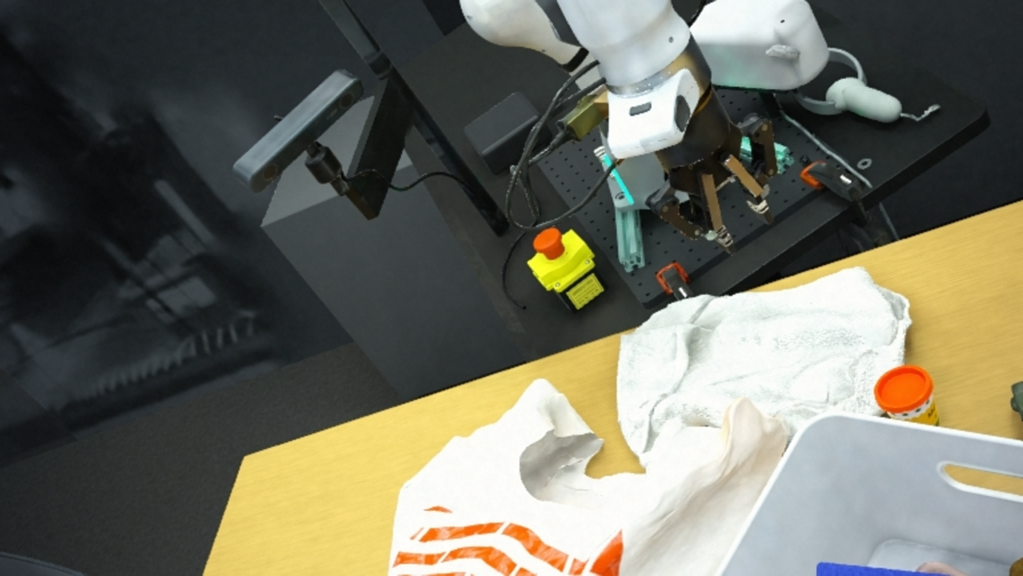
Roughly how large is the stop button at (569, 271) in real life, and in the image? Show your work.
Actual size ≈ 11.0 cm
Opposite edges: (538, 234), (594, 299)
Apparent size = √((594 − 538)² + (299 − 234)²) = 86 px
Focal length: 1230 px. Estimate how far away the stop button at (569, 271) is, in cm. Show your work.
Distance from the camera = focal length × actual size / apparent size = 1230 × 11.0 / 86 = 157.3 cm
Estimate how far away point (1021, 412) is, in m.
1.01
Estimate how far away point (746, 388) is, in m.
1.23
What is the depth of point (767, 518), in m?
0.94
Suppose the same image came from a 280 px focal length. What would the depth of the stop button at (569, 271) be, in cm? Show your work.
Distance from the camera = focal length × actual size / apparent size = 280 × 11.0 / 86 = 35.8 cm
